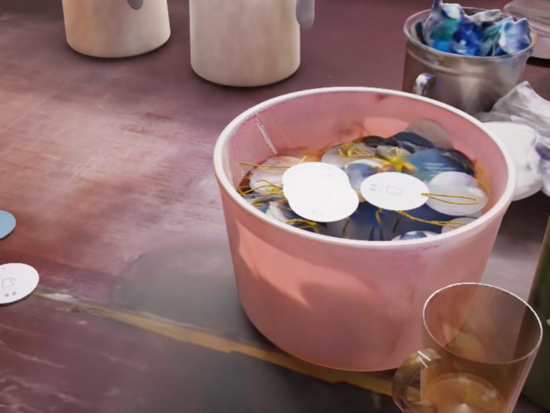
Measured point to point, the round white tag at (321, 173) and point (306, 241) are 11.8 centimetres apart.
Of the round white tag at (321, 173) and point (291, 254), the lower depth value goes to point (291, 254).
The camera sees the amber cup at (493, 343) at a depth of 55.1 centimetres.
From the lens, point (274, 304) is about 56.2 centimetres away.
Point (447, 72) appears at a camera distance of 83.0 centimetres.
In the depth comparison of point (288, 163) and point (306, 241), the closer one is point (306, 241).
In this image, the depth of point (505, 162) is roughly 57.5 centimetres.
